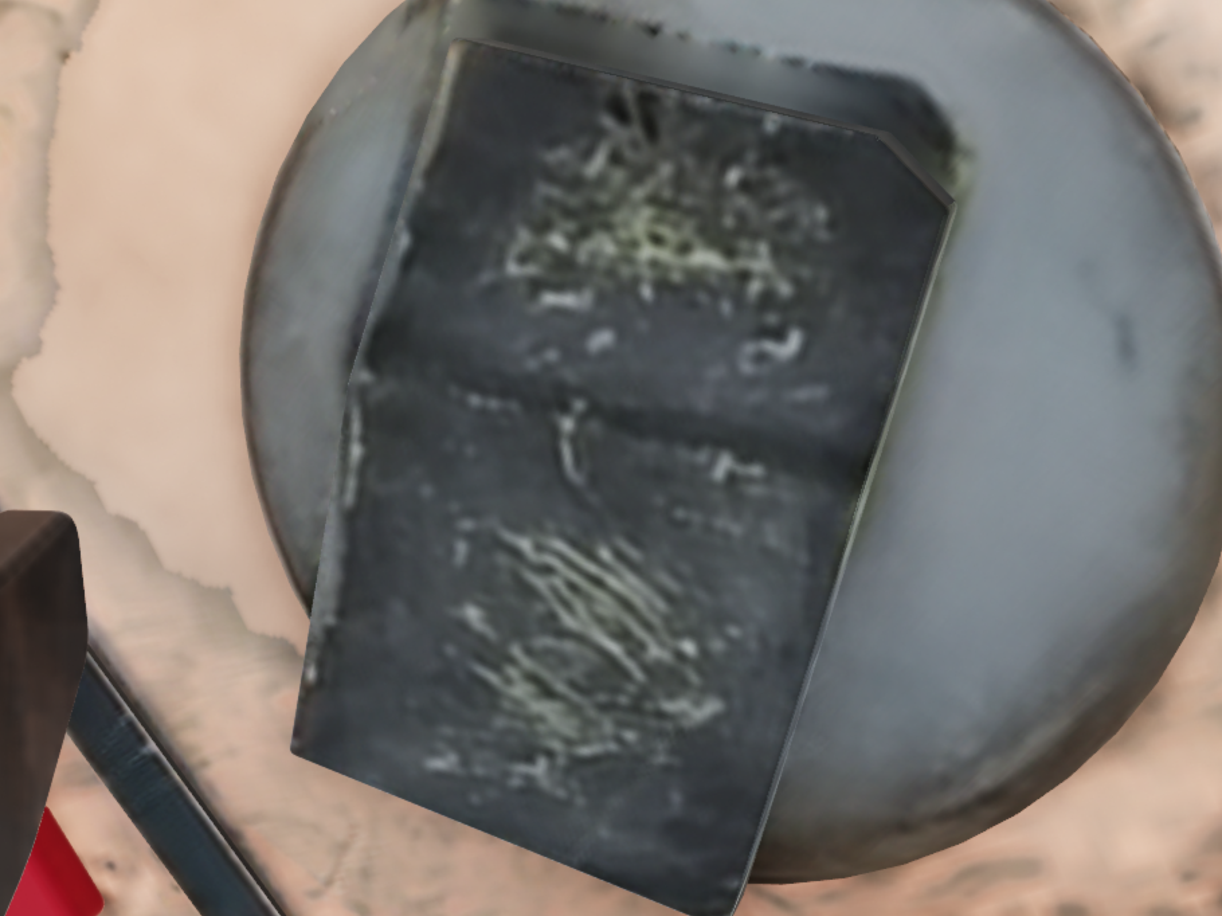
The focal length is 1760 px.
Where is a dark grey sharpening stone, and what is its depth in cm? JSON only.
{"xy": [689, 532], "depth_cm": 22.9}
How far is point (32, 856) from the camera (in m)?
0.282
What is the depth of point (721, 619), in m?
0.231
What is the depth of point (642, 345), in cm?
22.4
